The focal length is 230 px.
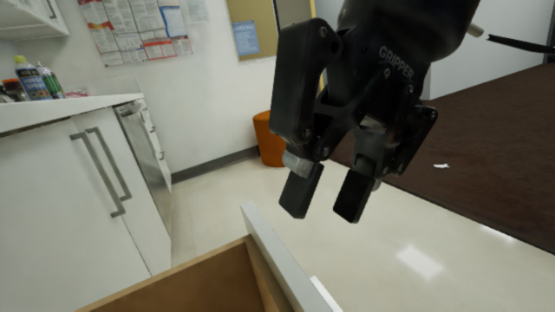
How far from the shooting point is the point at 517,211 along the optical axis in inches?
43.09

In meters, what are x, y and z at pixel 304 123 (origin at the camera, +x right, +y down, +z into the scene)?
(0.014, -0.016, 0.118)

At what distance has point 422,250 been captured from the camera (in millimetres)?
1001

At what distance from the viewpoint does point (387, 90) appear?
0.477 feet

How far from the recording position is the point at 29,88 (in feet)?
2.94

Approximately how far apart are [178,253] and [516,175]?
199.0 cm

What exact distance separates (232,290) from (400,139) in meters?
0.30

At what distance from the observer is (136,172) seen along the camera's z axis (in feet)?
3.34

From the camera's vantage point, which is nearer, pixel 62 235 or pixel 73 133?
pixel 62 235

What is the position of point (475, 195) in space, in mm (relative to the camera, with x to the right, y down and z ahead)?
(1075, 214, 1259)

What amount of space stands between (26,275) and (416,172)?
1815mm

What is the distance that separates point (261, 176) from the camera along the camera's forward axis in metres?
2.02

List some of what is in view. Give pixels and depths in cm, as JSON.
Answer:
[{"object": "dishwasher door", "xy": [138, 139], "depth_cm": 122.1}, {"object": "spray can", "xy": [22, 74], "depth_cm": 87.7}]

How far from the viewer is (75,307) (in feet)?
1.24

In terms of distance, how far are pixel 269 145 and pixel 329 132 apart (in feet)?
6.39

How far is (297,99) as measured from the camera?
0.367 feet

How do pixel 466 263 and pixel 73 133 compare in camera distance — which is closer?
pixel 73 133

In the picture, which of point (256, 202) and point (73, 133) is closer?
point (73, 133)
